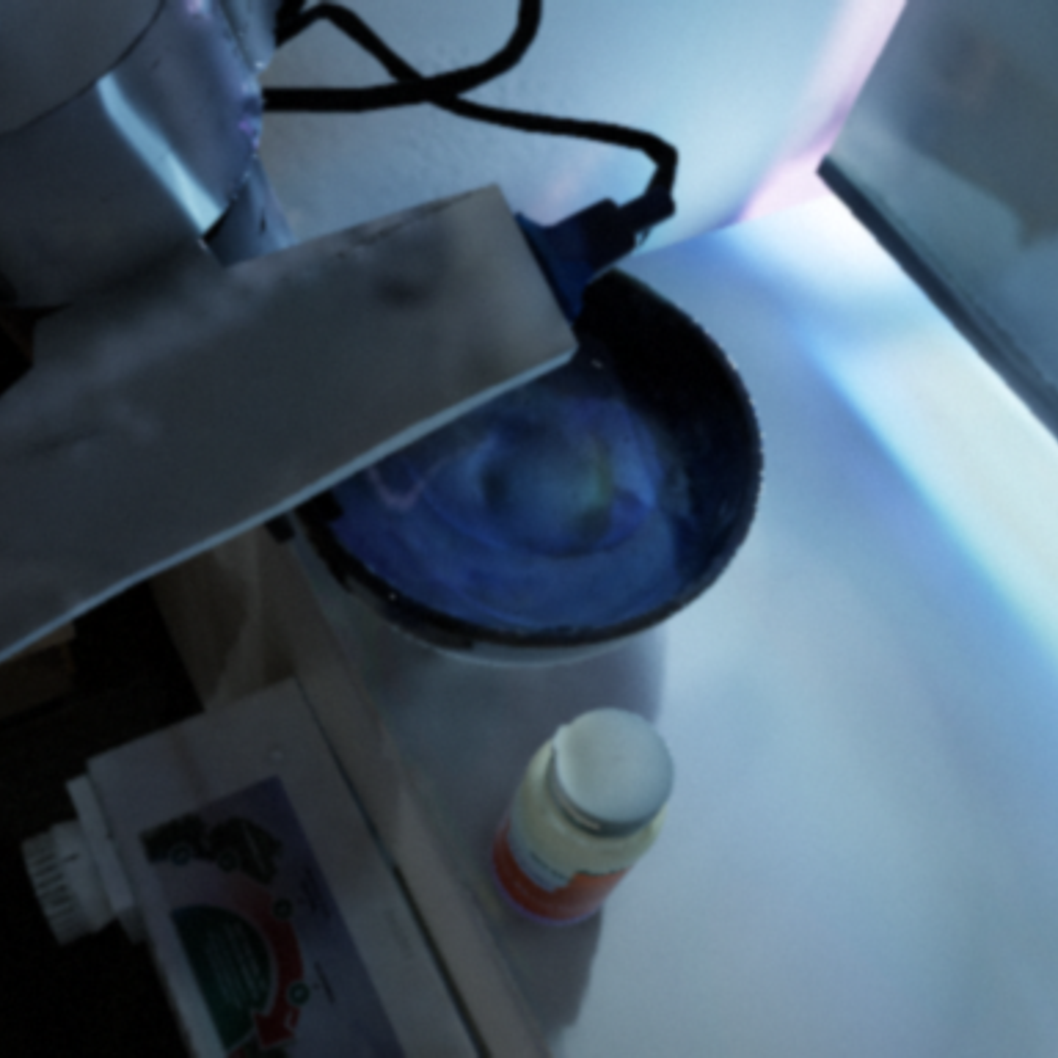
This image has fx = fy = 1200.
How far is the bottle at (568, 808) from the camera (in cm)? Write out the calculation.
True size: about 4.6 cm
Endpoints: (523, 778), (641, 856)
Size in pixels = sqrt((641 - 523)^2 + (856 - 778)^2) = 141 px
Distance = focal length * true size / size in pixels = 1200 * 4.6 / 141 = 39.1 cm
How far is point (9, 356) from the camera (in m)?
1.520
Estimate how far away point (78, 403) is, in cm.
22.9
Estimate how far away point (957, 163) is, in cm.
57.8
